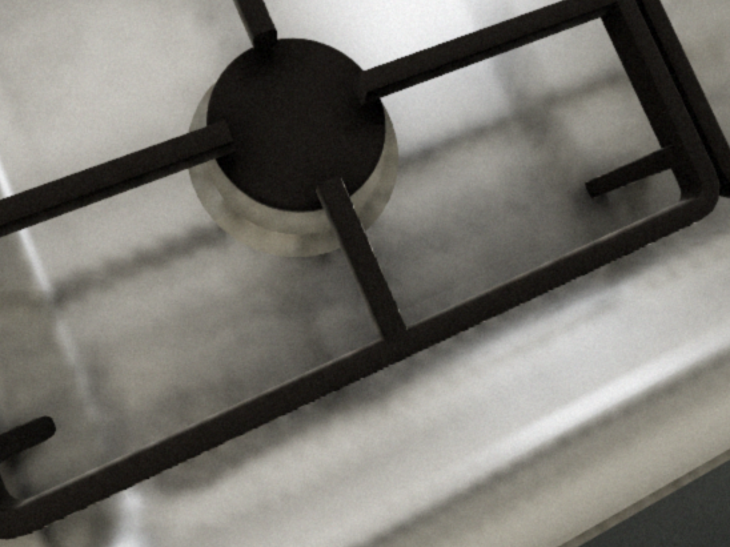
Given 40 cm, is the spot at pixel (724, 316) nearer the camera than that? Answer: yes
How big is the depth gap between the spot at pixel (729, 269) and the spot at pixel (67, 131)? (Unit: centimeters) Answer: 3.2 cm
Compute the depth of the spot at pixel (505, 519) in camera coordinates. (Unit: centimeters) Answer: 16.6 cm
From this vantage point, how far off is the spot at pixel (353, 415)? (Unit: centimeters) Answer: 18.1 cm
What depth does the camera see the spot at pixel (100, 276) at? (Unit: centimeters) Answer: 17.2 cm
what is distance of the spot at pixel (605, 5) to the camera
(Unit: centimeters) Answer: 16.9 cm
